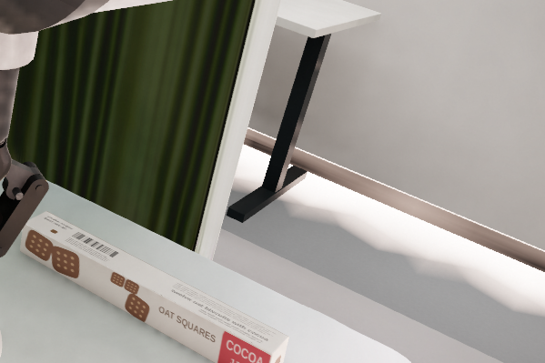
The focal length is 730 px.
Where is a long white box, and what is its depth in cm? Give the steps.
Pixel: (185, 304)
Endpoints: (140, 320), (167, 273)
Size in the image = √((167 - 140)² + (320 - 273)²) = 54 px
Physical size ≈ 5.5 cm
Depth = focal length × physical size / size in the image = 730 × 5.5 / 54 = 74.4 cm
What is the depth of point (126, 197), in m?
1.278
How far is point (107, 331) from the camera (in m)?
0.728
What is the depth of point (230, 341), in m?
0.701
